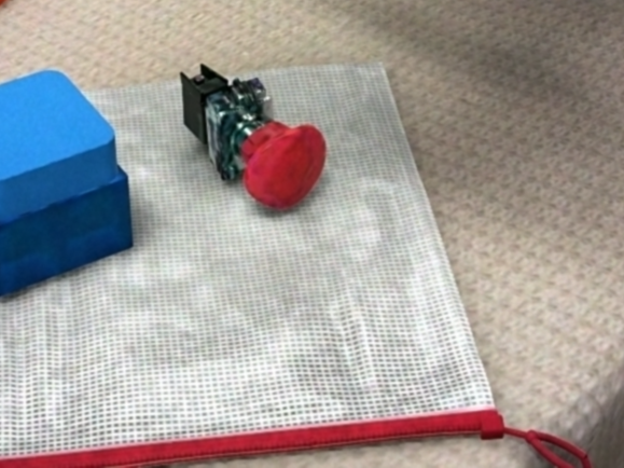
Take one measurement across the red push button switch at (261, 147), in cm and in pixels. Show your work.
True size ≈ 7.8 cm
Opposite edges: (181, 80), (312, 189)
Size in pixels = √((312 - 181)² + (189 - 80)²) = 170 px
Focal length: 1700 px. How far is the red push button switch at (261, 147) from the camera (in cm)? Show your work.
Depth = focal length · true size / size in pixels = 1700 · 7.8 / 170 = 78.0 cm
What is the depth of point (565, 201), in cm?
74.4
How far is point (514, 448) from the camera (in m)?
0.626
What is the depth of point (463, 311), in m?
0.678
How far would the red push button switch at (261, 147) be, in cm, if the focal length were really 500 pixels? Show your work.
Depth = focal length · true size / size in pixels = 500 · 7.8 / 170 = 22.9 cm
